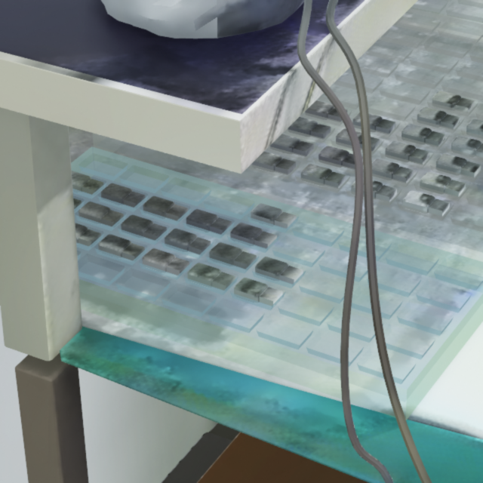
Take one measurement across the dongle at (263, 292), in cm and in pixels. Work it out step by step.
Physical size: about 2.9 cm
Endpoints: (236, 284), (279, 298)
Size in the image = sqrt((279 - 236)^2 + (298 - 284)^2) = 45 px
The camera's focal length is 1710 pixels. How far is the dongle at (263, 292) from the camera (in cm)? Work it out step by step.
Distance = focal length * physical size / size in the image = 1710 * 2.9 / 45 = 110.2 cm
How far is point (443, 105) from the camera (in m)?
1.251
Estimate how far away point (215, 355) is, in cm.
106.6
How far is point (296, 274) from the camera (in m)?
1.091
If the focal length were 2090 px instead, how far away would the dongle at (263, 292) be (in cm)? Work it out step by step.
Distance = focal length * physical size / size in the image = 2090 * 2.9 / 45 = 134.7 cm
